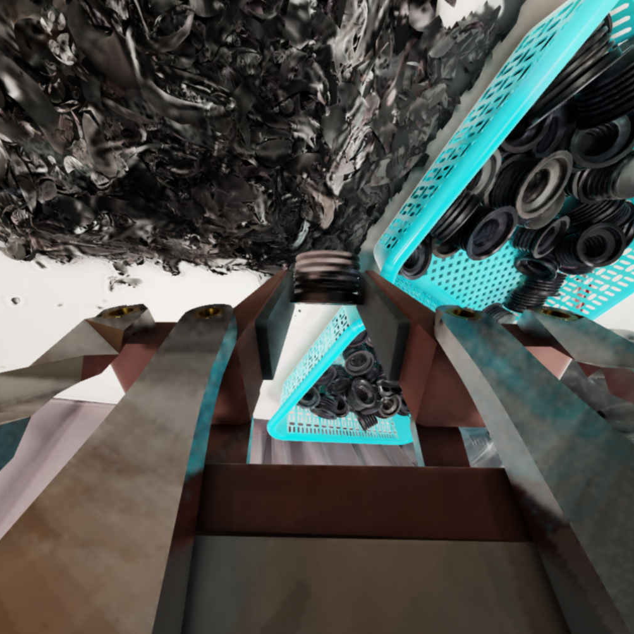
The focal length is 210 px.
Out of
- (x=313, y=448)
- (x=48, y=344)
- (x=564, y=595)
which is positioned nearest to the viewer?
(x=564, y=595)

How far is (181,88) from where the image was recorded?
0.264 feet

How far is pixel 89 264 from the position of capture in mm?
154

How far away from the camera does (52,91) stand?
81 millimetres

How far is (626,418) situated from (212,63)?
21.96 inches

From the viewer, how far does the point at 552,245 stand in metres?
0.209

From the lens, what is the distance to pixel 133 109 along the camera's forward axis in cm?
9.1

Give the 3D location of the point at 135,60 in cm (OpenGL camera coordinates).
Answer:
(-6.3, 8.9, -7.3)

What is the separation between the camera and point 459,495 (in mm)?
18

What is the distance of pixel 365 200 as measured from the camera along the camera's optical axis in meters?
0.162

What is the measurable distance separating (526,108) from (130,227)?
21.2cm

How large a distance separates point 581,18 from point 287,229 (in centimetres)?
15.0

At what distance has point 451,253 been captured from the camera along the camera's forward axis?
0.182 m

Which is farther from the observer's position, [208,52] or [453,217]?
[453,217]

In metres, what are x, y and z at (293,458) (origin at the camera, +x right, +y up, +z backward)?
(-0.039, -0.234, -0.343)

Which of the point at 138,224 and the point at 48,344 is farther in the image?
the point at 48,344

